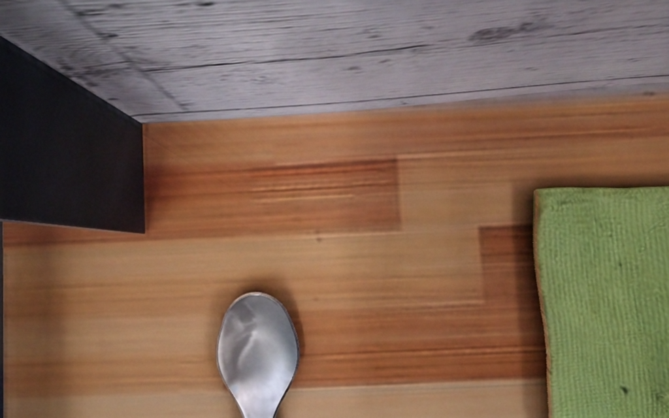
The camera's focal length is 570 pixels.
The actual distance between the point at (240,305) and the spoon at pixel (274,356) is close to 1.0 inches.
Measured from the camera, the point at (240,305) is 8.7 inches away.
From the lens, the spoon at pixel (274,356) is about 8.9 inches away.
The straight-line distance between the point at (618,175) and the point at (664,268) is 1.6 inches.
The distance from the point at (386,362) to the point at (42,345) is 5.5 inches.
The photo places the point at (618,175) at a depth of 9.0 inches.
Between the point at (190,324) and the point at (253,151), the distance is 3.0 inches.
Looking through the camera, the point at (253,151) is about 9.2 inches away.
